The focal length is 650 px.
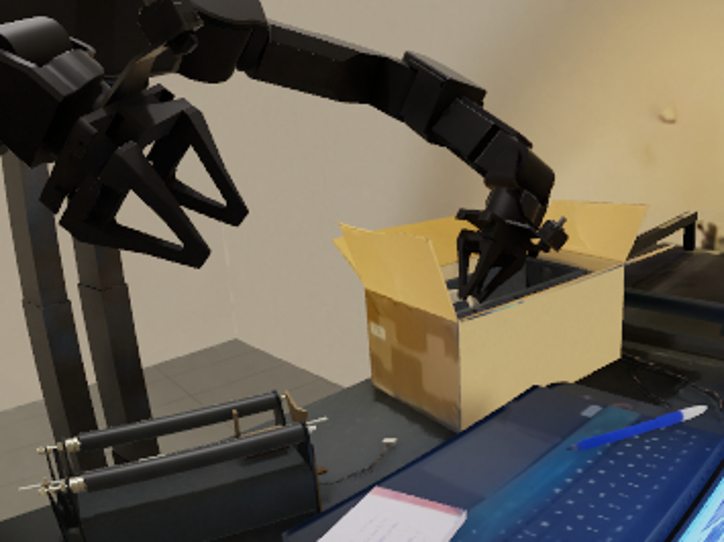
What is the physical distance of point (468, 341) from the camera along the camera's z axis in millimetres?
661

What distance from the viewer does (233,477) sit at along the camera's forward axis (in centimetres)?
53.4

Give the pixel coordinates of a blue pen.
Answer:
(674, 416)

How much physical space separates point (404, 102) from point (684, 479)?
0.698 metres

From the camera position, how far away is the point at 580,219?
88.7 centimetres

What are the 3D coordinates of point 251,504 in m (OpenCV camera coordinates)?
(-0.093, 0.198, 0.525)

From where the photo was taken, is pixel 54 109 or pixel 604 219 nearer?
pixel 54 109

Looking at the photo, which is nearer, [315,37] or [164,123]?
[164,123]

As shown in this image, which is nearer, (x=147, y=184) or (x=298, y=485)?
(x=147, y=184)

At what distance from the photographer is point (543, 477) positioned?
0.536 metres

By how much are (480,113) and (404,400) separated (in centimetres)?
41.2

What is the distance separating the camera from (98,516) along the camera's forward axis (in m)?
0.477

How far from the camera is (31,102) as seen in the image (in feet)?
1.106

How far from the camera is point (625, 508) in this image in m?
0.475

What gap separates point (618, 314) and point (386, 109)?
488mm

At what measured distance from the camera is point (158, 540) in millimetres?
493

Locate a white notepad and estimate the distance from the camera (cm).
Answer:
(376, 530), 47.8 cm

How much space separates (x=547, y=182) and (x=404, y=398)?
321 mm

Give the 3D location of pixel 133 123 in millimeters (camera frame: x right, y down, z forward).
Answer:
(-132, -83, 354)
